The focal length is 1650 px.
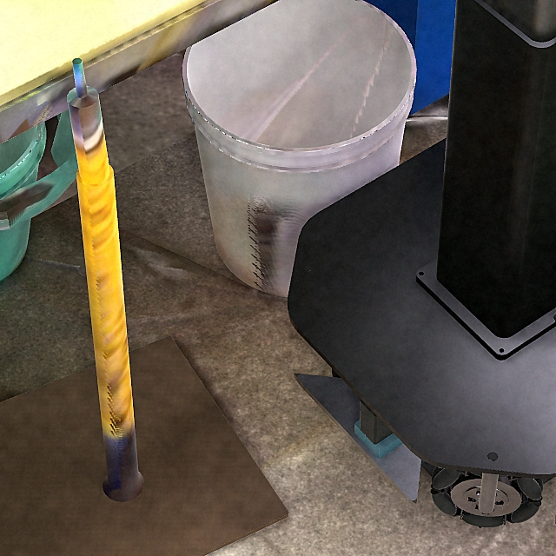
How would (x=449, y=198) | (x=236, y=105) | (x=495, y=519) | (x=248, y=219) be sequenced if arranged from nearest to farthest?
(x=449, y=198) < (x=495, y=519) < (x=248, y=219) < (x=236, y=105)

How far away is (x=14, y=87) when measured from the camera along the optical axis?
1.75m

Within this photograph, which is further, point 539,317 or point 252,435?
point 252,435

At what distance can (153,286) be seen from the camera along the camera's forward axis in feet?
8.34

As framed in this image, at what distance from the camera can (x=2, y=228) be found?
2348 millimetres

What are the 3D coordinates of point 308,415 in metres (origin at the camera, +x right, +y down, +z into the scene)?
(0.045, 0.199, 2.387)

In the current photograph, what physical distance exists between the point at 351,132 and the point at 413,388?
0.62 metres

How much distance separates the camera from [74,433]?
2.36 m

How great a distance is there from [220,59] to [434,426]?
2.292 feet

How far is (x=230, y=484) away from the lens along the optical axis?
2.31m

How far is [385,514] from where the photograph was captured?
228.2 cm

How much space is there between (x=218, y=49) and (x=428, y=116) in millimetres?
475

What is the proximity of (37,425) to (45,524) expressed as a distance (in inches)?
6.50

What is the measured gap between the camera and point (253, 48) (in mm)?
2480

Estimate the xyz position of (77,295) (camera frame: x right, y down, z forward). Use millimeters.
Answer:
(-307, 27, 2532)

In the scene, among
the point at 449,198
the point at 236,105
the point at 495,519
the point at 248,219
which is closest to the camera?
the point at 449,198

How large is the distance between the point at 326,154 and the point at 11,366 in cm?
59.0

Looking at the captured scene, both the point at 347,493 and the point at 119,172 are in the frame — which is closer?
the point at 347,493

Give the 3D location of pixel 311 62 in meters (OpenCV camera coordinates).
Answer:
(0.051, -0.328, 2.520)

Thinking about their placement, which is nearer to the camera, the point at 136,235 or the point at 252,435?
the point at 252,435

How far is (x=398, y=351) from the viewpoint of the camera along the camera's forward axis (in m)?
2.14

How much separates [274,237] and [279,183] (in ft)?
0.43

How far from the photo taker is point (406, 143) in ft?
8.92
